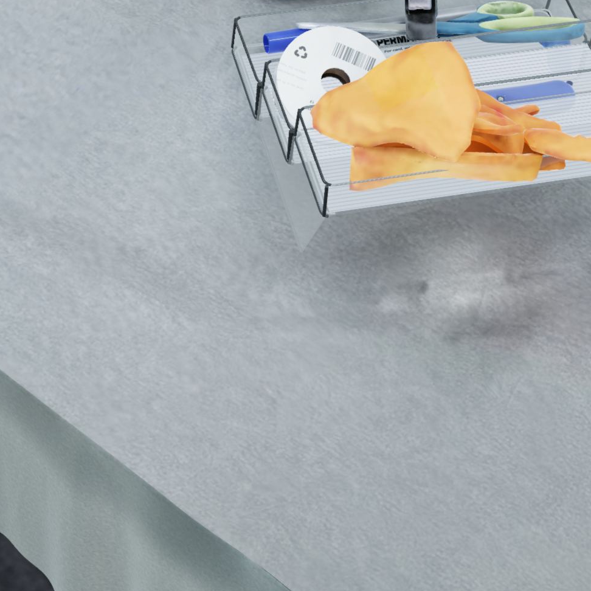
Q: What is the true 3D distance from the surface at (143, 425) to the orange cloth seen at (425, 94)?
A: About 0.28 metres
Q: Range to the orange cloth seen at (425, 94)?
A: About 1.51 metres
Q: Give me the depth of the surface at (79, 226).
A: About 1.59 metres
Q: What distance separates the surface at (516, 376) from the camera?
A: About 1.55 metres
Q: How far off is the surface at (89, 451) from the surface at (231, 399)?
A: About 0.10 metres
